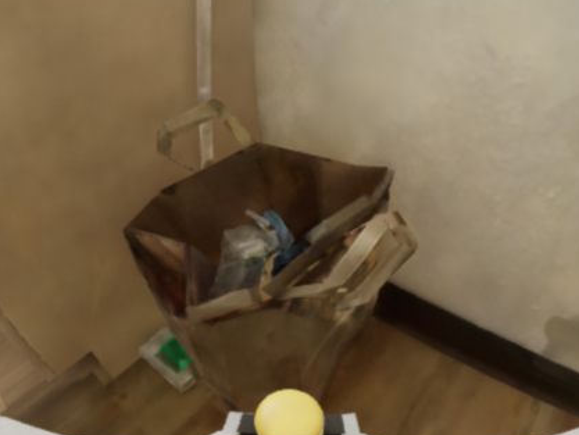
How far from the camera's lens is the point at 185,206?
51.9 centimetres

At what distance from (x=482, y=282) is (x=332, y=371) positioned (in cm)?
30.0

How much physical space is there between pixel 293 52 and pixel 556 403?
75.2cm

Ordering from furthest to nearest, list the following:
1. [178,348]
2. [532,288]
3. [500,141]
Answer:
1. [178,348]
2. [532,288]
3. [500,141]

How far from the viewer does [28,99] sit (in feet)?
1.216

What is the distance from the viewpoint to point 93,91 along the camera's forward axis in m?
0.432

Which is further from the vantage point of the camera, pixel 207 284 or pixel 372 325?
pixel 372 325

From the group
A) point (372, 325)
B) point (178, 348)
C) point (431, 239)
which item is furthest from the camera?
point (372, 325)

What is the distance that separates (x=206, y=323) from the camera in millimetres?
349

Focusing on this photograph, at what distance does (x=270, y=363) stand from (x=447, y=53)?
39.9 cm

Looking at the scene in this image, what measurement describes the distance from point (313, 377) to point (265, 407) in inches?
18.48

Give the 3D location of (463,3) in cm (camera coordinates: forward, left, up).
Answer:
(36.5, -18.6, 22.4)

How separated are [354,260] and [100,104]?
0.350 meters

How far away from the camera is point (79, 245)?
51.1cm

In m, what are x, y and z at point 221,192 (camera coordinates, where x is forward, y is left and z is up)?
(0.546, 0.092, 0.033)

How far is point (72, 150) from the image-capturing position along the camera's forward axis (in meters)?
0.445

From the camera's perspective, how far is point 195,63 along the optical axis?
532 mm

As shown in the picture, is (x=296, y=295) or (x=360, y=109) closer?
(x=296, y=295)

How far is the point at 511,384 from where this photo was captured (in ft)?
2.051

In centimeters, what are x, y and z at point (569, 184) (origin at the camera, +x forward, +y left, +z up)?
(39.4, -32.3, 2.9)

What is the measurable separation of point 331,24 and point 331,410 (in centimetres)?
59.6

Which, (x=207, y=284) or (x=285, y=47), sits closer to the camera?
(x=207, y=284)

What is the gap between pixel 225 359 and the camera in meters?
0.385
